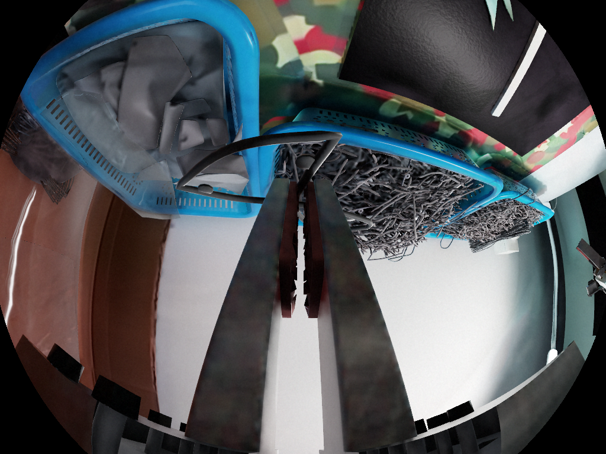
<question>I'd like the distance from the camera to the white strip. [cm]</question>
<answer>About 12.5 cm from the camera.</answer>
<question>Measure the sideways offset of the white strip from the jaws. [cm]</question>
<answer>Estimate: 20.0 cm to the right.</answer>
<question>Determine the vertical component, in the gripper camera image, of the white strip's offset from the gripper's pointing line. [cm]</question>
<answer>7.0 cm up in the wrist view.</answer>
